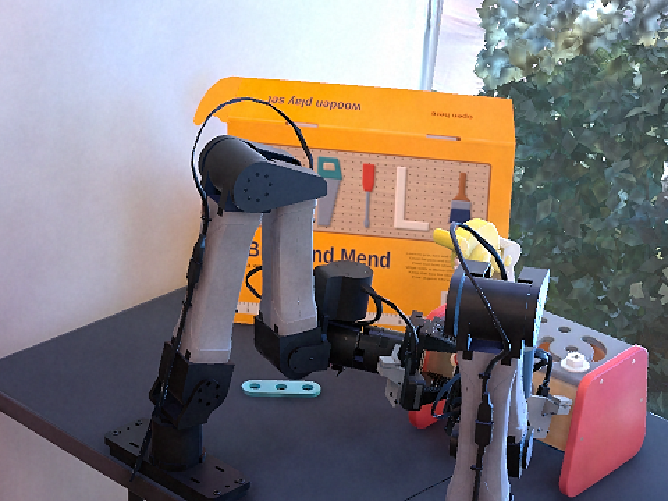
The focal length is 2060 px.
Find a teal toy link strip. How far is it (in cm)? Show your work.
Pixel: (295, 391)
Edge pixels: (242, 387), (319, 390)
Span in pixels = √((319 − 242)² + (390 − 387)²) = 77 px
Physical span ≈ 10.2 cm
Depth = focal length × physical span / span in pixels = 2060 × 10.2 / 77 = 272.9 cm
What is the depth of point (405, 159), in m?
2.76
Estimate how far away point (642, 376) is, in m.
2.54
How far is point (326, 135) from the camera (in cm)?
275.8
